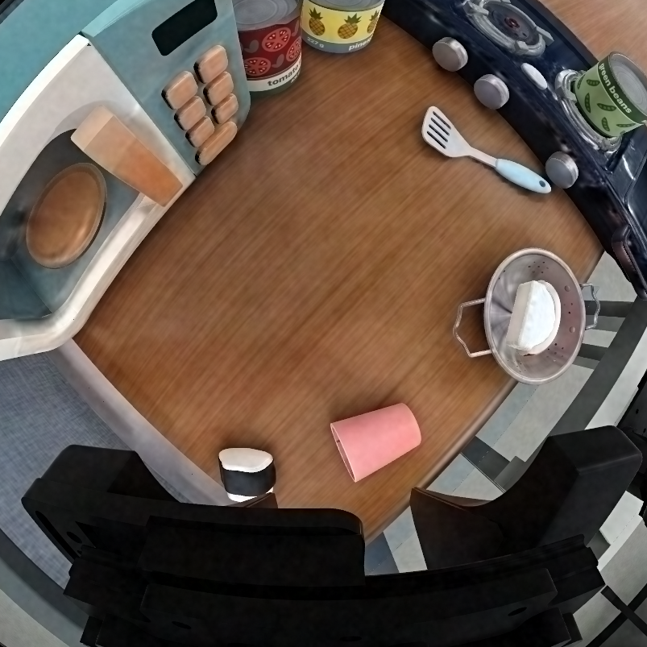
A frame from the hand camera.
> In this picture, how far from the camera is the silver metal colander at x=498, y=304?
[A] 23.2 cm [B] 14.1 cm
A
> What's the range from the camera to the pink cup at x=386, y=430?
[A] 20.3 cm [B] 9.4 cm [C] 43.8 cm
A
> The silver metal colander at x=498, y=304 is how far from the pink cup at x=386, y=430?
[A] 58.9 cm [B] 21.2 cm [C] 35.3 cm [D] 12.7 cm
D
